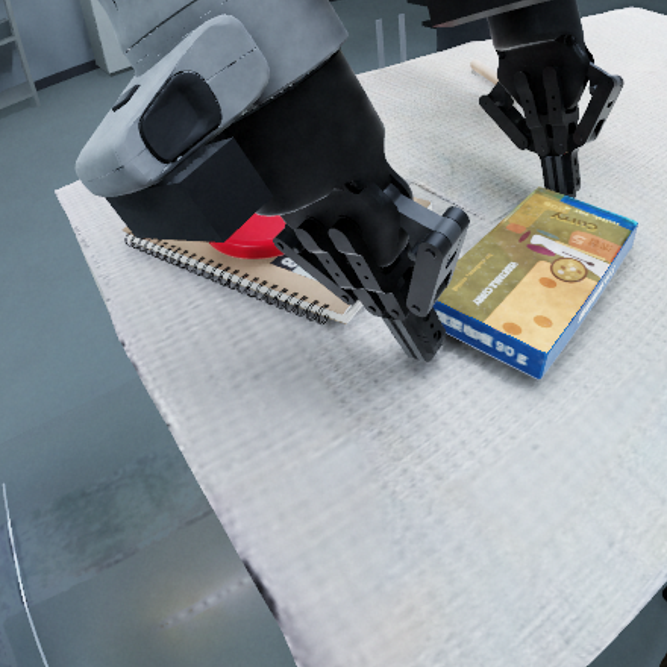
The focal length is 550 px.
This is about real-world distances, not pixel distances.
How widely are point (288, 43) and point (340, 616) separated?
23.5cm

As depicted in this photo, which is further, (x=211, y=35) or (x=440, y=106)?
(x=440, y=106)

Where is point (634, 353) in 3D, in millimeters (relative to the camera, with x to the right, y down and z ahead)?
(184, 19, 304)

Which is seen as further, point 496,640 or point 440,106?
point 440,106

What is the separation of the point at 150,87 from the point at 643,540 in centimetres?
28.5

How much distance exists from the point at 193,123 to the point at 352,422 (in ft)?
0.594

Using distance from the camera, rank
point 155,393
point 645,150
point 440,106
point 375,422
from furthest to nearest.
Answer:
1. point 440,106
2. point 645,150
3. point 155,393
4. point 375,422

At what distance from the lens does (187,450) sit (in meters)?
0.288

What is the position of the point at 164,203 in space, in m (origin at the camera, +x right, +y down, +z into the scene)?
(-0.060, -0.045, 0.184)

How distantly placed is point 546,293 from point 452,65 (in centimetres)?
50.4

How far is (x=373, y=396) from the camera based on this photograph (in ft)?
1.007

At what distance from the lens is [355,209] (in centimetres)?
23.5

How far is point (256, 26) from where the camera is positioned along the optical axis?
172 mm

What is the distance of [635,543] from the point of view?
0.730ft

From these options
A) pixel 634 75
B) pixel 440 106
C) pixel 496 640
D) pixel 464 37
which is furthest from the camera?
pixel 464 37

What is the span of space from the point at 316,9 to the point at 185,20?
0.170ft

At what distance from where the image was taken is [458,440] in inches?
11.05

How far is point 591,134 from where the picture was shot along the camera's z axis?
1.202ft

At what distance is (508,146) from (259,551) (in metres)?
0.434

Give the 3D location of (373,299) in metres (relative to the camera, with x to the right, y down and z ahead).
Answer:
(0.021, -0.018, 0.288)

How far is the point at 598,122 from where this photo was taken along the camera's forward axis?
1.152 feet

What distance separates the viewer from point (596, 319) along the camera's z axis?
1.076ft

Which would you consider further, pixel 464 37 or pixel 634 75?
pixel 464 37
